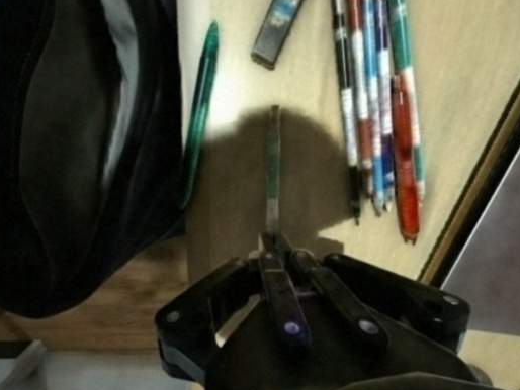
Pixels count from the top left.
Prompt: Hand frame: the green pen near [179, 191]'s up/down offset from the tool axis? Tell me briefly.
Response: Should be 39mm up.

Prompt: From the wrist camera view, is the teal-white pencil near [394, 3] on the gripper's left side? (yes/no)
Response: no

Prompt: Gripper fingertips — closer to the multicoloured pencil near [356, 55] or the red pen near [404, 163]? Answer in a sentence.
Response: The red pen is nearest.

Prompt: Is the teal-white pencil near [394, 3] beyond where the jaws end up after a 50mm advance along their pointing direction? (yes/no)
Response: no

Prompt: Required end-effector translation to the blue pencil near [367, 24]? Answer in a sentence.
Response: You'd move 65mm to the right, 160mm up and 20mm forward.

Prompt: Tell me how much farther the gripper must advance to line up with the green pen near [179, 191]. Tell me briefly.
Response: Approximately 20mm.

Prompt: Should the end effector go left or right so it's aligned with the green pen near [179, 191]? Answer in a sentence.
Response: The answer is left.

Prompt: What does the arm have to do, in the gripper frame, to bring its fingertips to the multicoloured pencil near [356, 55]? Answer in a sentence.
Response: The TCP reaches the multicoloured pencil near [356, 55] after a tool-frame translation of 61mm to the right, 142mm up and 22mm forward.

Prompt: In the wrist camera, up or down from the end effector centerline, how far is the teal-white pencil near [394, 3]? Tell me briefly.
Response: 173mm up.

